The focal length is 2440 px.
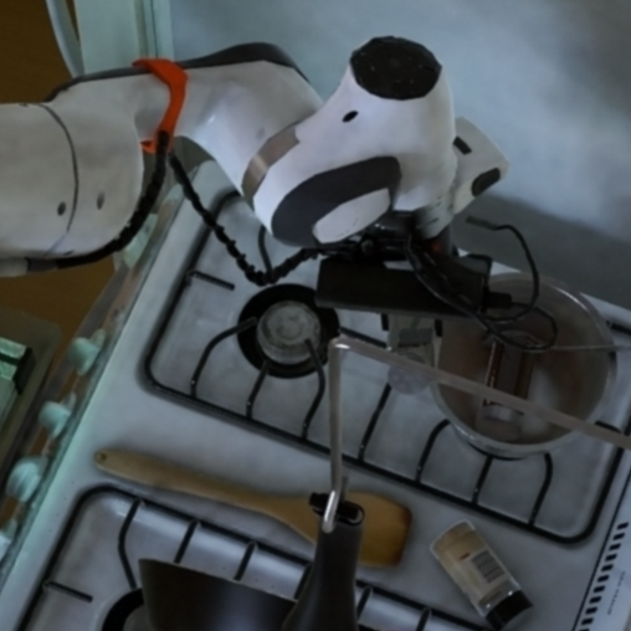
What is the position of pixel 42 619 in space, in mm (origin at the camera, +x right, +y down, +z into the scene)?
(-254, 283, 2271)

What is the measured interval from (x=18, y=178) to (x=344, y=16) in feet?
2.173

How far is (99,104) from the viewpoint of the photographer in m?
1.754

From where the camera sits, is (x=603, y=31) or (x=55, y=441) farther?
(x=55, y=441)

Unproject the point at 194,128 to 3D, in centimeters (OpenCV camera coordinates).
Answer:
(-9.5, -14.7, 191.2)

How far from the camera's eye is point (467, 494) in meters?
2.329

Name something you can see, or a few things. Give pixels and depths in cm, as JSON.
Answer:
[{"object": "spice container", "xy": [473, 580], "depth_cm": 222.8}, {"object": "knob", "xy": [82, 353], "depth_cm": 241.0}, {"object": "stove grate", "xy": [214, 342], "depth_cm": 233.3}, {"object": "wooden spoon", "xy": [180, 477], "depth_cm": 229.3}]

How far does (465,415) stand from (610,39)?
40.3cm

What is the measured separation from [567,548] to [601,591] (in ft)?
0.245

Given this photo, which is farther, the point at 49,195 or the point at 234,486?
the point at 234,486

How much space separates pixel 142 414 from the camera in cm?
233.3

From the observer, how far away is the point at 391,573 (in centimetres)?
227.3

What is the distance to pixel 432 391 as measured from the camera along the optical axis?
2215 millimetres

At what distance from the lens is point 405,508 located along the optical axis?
228.2cm

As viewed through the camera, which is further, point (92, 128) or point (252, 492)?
point (252, 492)

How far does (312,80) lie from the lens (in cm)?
238.9

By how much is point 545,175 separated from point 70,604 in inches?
24.30

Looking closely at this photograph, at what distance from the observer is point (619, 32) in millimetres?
2088
